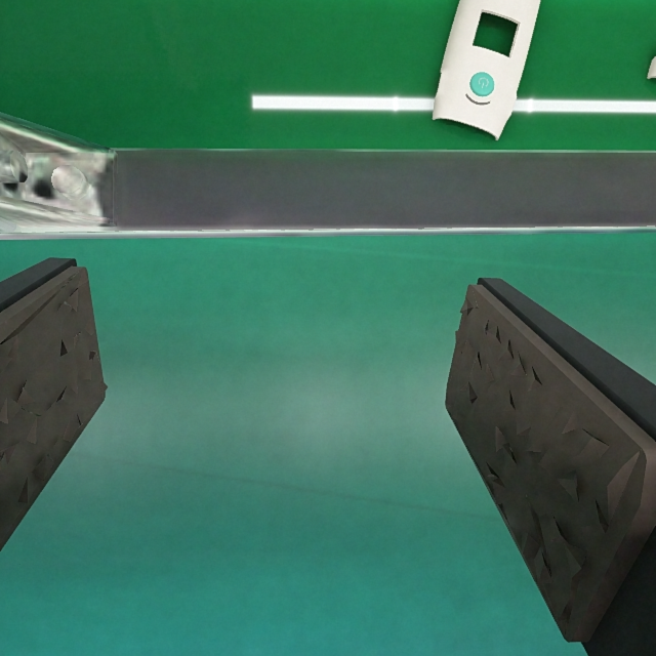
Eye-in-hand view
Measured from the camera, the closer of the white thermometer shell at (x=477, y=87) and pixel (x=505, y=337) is pixel (x=505, y=337).
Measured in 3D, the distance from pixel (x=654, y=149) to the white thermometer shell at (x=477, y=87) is 10 centimetres.
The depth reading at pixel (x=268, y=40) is 23 centimetres.
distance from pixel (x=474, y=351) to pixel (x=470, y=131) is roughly 19 centimetres
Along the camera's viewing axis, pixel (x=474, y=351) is 8 centimetres out.
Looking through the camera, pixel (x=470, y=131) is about 23 centimetres away.
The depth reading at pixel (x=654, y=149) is 24 centimetres.
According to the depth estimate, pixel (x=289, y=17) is 23 centimetres from the camera.
